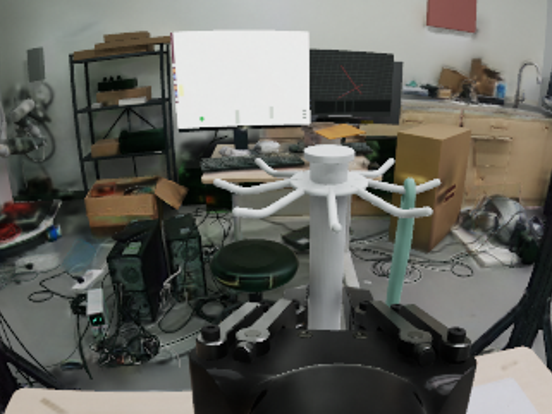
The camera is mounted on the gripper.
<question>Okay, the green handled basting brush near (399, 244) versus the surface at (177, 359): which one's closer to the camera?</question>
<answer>the green handled basting brush near (399, 244)</answer>
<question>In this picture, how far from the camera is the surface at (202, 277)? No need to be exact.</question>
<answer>6 feet</answer>
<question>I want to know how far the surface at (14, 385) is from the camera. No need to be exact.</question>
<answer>4 feet</answer>
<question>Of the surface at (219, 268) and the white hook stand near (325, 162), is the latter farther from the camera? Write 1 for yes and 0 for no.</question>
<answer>0</answer>
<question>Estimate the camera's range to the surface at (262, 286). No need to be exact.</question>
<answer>4 feet</answer>
